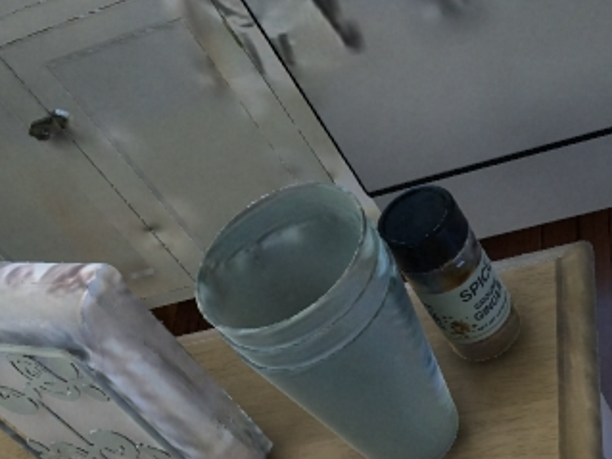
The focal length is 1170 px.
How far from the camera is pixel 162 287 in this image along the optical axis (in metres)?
2.165

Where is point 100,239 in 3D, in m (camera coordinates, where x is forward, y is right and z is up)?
(2.097, -0.363, -0.018)

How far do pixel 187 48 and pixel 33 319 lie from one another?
121.0cm

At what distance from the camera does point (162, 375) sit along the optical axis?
613mm

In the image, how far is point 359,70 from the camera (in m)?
1.718

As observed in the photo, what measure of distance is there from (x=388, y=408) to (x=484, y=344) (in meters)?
0.094

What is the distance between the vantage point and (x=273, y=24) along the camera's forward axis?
66.02 inches

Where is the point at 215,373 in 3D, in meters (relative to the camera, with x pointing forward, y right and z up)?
(0.754, -0.058, -0.093)

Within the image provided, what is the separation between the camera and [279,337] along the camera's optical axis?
52.0 cm

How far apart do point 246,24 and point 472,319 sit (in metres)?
1.133

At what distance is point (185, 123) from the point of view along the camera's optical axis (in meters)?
1.865

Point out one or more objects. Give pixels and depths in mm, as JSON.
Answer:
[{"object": "small cylindrical container", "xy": [440, 235], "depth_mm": 589}]

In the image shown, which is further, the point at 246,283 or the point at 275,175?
the point at 275,175

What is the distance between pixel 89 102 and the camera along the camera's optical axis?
1.856m

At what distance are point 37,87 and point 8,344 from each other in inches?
50.77

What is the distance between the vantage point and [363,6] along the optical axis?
1.635 m
